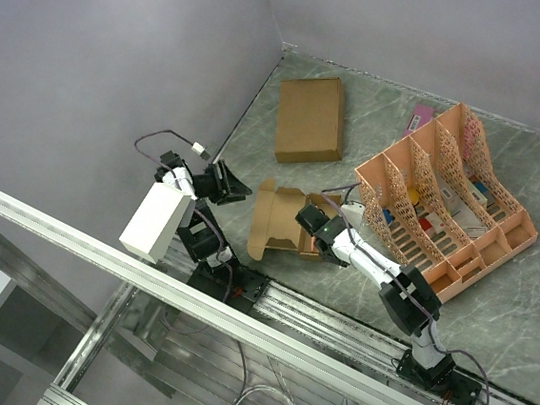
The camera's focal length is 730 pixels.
depth to the closed brown cardboard box @ (304, 117)	2.18 m
depth to point (295, 233)	2.01 m
depth to the orange file organizer rack @ (407, 151)	1.88 m
depth to point (510, 335)	1.81 m
depth to point (253, 214)	2.05 m
depth to point (403, 380)	1.81 m
